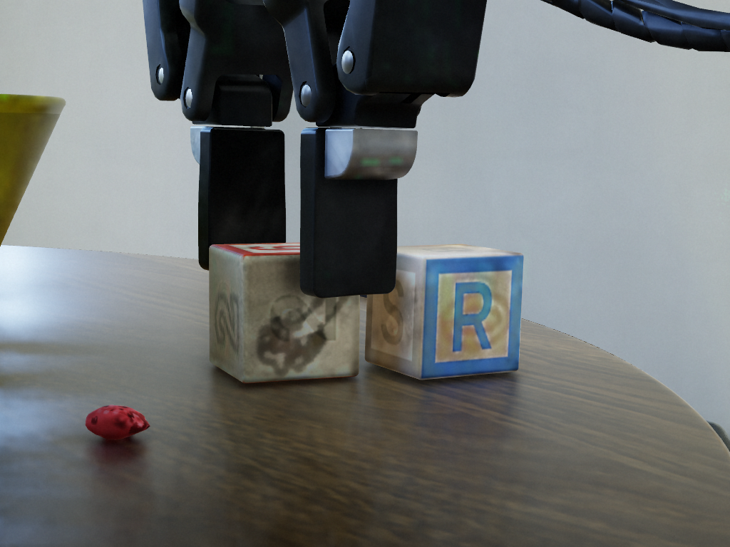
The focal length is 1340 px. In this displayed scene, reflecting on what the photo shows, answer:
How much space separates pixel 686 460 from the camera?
246 mm

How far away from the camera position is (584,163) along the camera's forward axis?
1.729m

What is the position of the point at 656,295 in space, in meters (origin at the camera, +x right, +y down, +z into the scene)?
(0.378, 0.029, 1.734)

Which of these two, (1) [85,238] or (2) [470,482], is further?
(1) [85,238]

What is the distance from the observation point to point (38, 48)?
1.833 m

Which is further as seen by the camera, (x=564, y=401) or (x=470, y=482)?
(x=564, y=401)

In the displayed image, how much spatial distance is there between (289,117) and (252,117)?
1.447m

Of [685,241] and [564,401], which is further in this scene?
[685,241]

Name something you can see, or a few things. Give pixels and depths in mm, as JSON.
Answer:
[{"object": "letter block", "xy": [286, 337], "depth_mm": 313}]

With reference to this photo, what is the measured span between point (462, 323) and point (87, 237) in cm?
158.6

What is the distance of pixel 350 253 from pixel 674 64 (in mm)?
1480

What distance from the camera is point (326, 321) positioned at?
316mm

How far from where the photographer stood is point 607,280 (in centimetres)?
174.2

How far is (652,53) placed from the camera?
170.1cm

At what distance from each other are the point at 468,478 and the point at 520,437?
34mm

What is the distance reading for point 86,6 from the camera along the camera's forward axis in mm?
1816

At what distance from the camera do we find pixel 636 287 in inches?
68.38

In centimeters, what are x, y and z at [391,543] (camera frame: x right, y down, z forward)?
(0.4, 3.9, 19.5)
